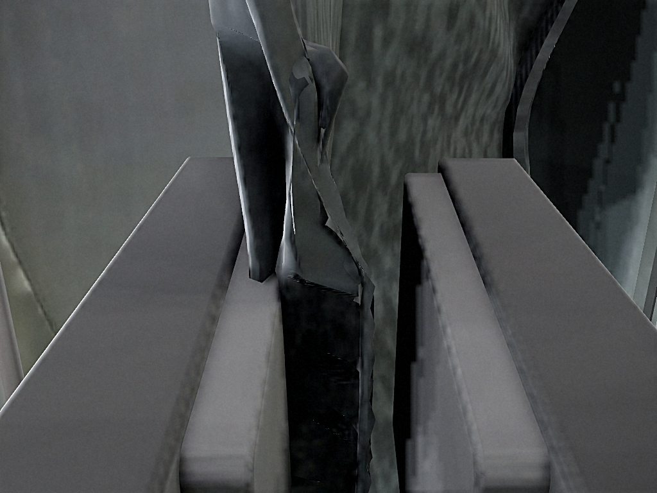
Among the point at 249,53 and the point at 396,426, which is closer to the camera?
the point at 249,53

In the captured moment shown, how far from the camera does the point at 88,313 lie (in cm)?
3.8

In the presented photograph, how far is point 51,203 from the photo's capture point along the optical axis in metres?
0.536

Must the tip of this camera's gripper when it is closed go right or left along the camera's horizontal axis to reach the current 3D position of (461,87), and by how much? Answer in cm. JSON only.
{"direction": "right", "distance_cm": 2.2}

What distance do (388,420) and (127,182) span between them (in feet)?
1.463

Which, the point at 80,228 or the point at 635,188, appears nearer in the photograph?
the point at 635,188

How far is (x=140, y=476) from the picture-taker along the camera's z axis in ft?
0.089

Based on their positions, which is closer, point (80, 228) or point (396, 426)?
point (396, 426)

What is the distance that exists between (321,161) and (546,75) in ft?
0.610

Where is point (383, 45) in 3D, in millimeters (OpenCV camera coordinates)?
(8, -30, 107)

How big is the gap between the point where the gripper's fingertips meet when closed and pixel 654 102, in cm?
11.3

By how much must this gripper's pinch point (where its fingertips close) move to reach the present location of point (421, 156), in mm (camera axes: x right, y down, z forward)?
(14, -21, 60)

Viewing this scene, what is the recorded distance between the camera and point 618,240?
16.9cm

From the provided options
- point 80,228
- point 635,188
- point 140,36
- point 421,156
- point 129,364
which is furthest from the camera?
point 80,228

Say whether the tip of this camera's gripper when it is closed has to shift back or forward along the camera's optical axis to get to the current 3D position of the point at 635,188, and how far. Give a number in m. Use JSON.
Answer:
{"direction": "forward", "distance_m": 0.094}

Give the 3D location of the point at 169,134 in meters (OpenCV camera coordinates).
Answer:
(-0.115, -0.081, 0.524)

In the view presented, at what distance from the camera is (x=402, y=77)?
0.114 metres

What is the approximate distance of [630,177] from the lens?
0.163 meters

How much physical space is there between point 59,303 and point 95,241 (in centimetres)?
6.2

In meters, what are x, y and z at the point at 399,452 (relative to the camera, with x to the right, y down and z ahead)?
(0.006, 0.018, 0.064)

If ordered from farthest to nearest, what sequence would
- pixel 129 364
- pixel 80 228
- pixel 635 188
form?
pixel 80 228 → pixel 635 188 → pixel 129 364

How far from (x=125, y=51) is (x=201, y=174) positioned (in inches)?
18.68

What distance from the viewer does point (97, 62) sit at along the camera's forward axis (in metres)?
0.498

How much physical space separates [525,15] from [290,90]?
0.127 m

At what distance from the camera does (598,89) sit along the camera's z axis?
0.176 m

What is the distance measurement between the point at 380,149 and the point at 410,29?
0.019 meters

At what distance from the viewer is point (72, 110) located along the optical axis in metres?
0.509
